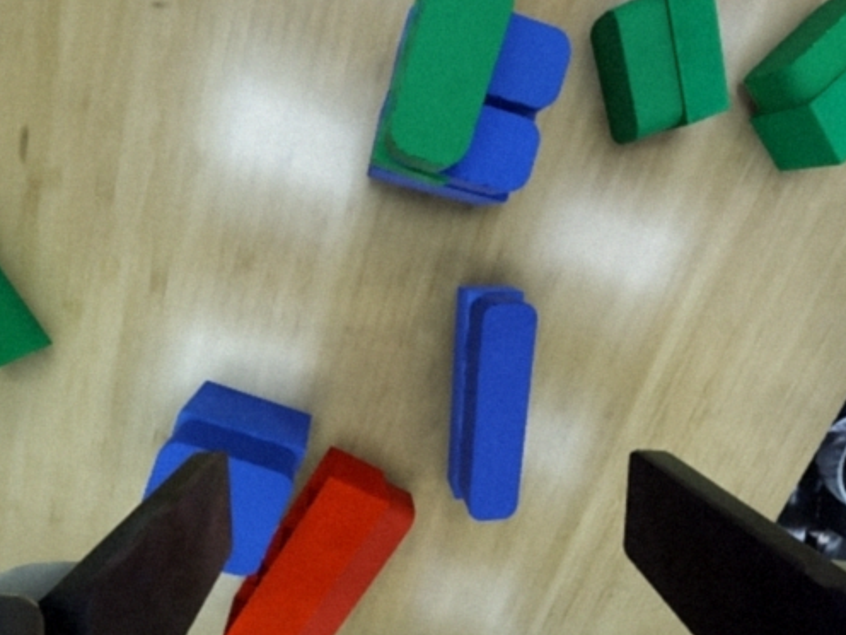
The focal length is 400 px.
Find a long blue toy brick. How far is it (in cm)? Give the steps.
Pixel: (483, 403)
Edge pixels: (485, 520), (498, 287)
Span in the image = sqrt((498 - 485)^2 + (520 - 287)^2) = 233 px
Real span: about 12.8 cm
Distance from the camera = focal length * real span / span in the image = 400 * 12.8 / 233 = 22.0 cm
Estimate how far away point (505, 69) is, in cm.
14.9
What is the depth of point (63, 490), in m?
0.23
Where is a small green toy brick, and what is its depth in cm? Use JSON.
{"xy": [669, 91], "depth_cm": 18.7}
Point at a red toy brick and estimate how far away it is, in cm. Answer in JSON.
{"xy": [282, 611], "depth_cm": 23.2}
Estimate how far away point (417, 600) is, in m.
0.28
